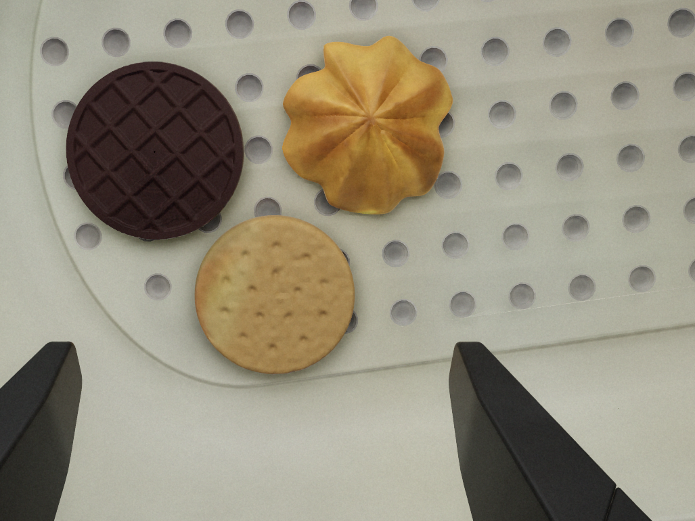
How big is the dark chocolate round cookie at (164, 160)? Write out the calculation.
Real size ≈ 4.5 cm
Opposite edges: (91, 86), (218, 214)
Size in pixels = √((218 - 91)² + (214 - 86)²) = 180 px
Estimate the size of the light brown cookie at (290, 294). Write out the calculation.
Real size ≈ 4.1 cm
Opposite edges: (194, 294), (354, 294)
Size in pixels = 354 - 194 = 160 px
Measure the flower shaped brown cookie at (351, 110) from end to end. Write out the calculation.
Real size ≈ 4.2 cm
Opposite edges: (306, 74), (437, 179)
Size in pixels = √((437 - 306)² + (179 - 74)²) = 168 px
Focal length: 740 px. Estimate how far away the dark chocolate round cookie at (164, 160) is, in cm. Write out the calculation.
Depth = focal length × real size / size in pixels = 740 × 4.5 / 180 = 18.5 cm
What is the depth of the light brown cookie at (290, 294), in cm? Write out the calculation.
Depth = focal length × real size / size in pixels = 740 × 4.1 / 160 = 19.0 cm
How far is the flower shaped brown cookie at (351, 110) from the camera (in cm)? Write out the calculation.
Depth = focal length × real size / size in pixels = 740 × 4.2 / 168 = 18.5 cm
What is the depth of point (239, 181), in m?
0.19
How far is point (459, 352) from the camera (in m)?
0.12
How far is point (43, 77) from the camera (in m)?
0.19
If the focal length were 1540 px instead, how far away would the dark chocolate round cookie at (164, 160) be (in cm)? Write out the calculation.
Depth = focal length × real size / size in pixels = 1540 × 4.5 / 180 = 38.5 cm
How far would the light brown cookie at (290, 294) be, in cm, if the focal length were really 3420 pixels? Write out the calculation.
Depth = focal length × real size / size in pixels = 3420 × 4.1 / 160 = 87.6 cm
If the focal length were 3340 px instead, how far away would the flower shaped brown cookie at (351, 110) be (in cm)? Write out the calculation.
Depth = focal length × real size / size in pixels = 3340 × 4.2 / 168 = 83.5 cm
